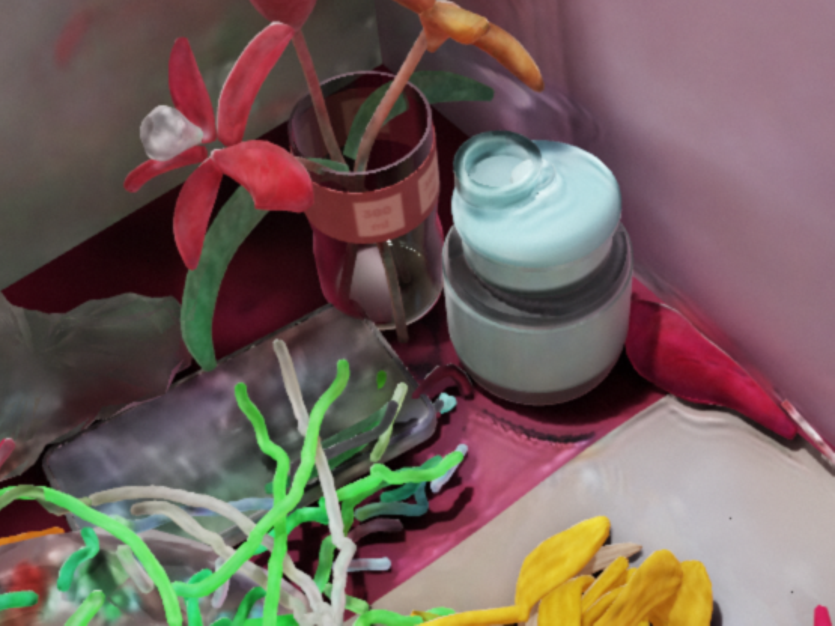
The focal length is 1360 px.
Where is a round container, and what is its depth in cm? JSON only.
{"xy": [515, 358], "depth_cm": 56.6}
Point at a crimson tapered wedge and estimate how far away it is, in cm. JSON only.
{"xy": [667, 351], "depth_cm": 58.3}
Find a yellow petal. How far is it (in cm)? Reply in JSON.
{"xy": [622, 566], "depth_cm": 52.8}
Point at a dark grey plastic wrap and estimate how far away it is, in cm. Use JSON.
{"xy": [115, 339], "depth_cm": 60.8}
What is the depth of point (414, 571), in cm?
55.6
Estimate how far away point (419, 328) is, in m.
0.632
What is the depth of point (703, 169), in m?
0.540
